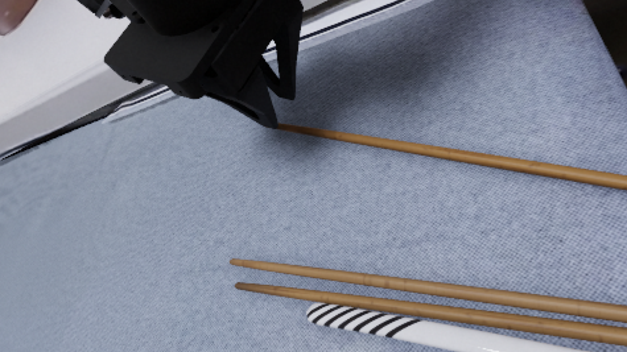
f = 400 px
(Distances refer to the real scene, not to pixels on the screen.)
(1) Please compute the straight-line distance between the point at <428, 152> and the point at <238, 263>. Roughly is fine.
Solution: 14 cm.
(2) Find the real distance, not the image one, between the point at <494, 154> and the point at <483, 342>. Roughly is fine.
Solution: 9 cm.
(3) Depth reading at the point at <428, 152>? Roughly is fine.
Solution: 23 cm.
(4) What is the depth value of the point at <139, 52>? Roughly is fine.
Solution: 20 cm.
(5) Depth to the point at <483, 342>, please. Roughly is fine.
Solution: 16 cm.
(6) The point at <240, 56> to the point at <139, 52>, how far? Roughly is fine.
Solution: 5 cm.
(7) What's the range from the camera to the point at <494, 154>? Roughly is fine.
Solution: 21 cm.
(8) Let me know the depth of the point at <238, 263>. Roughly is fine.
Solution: 26 cm.
